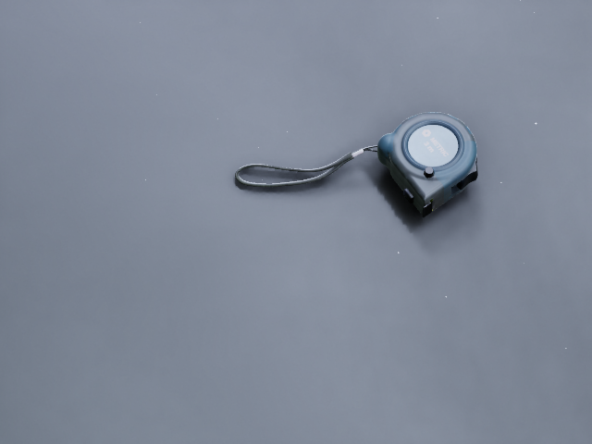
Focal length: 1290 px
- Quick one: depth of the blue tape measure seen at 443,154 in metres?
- approx. 0.876 m
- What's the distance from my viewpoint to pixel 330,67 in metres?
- approx. 0.961 m
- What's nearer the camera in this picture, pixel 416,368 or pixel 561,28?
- pixel 416,368
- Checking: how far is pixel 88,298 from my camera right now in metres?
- approx. 0.854 m
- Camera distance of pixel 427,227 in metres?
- approx. 0.883 m
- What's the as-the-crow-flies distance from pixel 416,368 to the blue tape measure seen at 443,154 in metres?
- approx. 0.151 m
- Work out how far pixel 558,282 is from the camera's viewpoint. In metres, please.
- approx. 0.859 m
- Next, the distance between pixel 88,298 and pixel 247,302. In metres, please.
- approx. 0.105 m
